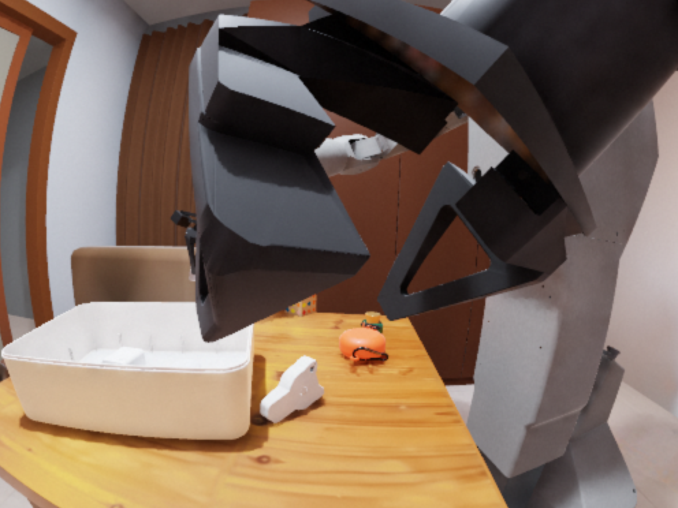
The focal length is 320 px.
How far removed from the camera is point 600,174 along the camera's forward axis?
348mm

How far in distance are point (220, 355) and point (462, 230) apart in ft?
4.67

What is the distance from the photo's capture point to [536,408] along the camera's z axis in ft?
1.22

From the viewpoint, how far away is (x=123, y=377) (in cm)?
24.1

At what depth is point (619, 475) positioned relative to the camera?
384 millimetres

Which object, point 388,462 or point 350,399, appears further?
point 350,399

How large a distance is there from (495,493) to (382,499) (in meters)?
0.10

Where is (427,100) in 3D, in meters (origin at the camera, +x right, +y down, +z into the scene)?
(0.024, -0.044, 0.081)

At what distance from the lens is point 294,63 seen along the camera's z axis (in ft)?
0.21

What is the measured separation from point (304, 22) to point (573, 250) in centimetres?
181.0

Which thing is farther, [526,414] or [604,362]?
[604,362]

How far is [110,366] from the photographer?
0.776ft

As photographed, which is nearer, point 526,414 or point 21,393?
point 21,393

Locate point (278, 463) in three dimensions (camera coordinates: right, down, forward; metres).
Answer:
(-0.060, 0.194, 0.251)

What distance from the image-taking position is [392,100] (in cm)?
7.8

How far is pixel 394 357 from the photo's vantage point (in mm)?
519

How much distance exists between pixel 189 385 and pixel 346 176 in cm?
141.9
